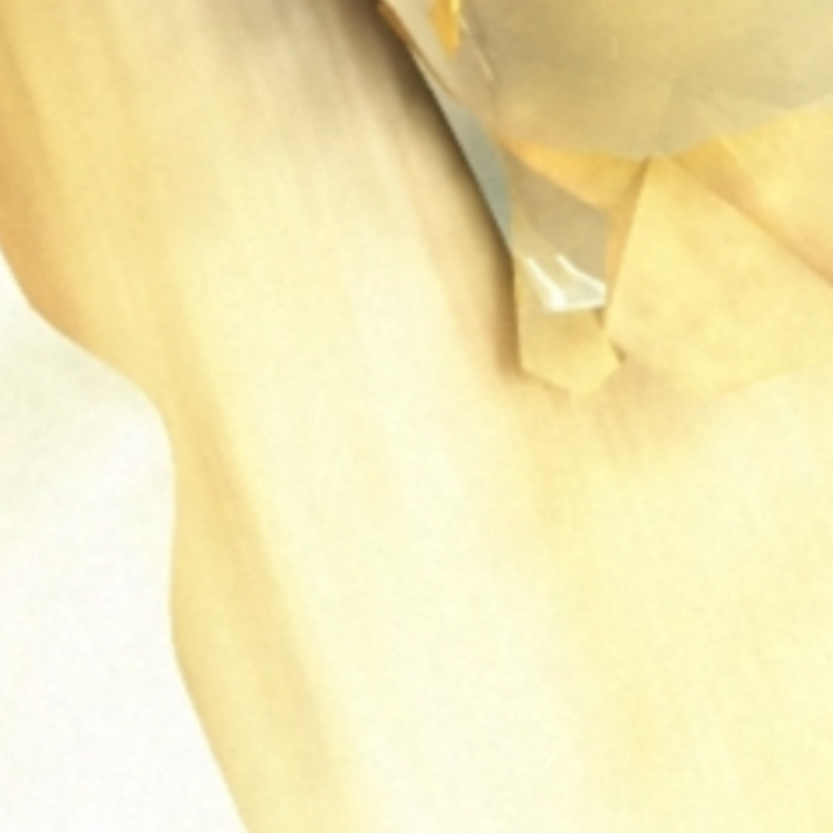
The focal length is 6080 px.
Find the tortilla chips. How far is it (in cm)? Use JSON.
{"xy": [803, 285], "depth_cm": 45.1}
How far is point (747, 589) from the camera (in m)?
0.467
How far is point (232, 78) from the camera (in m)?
0.433
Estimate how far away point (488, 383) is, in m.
0.447
